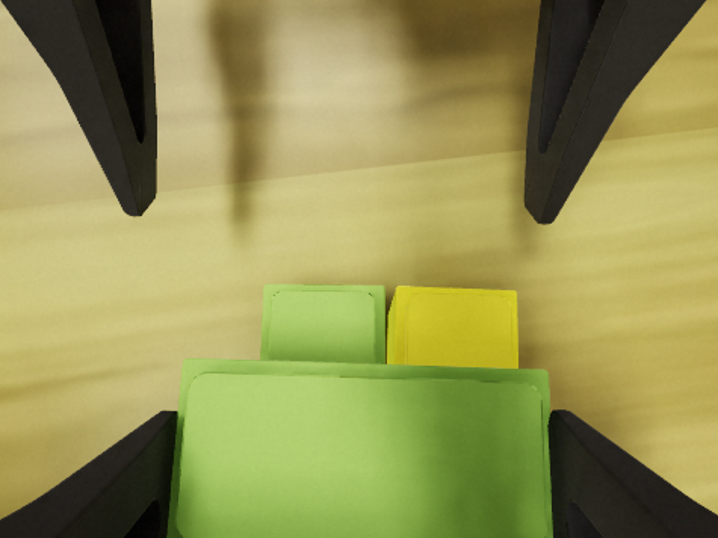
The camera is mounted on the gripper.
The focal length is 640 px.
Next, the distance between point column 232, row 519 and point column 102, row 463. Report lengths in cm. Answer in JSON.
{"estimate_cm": 2.4}
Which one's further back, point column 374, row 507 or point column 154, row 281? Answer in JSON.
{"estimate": "point column 154, row 281"}
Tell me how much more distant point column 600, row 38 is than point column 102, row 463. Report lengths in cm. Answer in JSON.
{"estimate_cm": 2.9}
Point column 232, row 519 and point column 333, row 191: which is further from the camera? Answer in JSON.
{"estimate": "point column 333, row 191"}
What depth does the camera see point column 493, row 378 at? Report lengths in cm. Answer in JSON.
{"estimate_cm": 11.1}
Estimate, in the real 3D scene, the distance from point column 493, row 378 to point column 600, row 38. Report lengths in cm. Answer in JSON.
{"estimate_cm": 6.4}
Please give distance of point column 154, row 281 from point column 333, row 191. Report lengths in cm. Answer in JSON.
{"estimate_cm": 6.5}
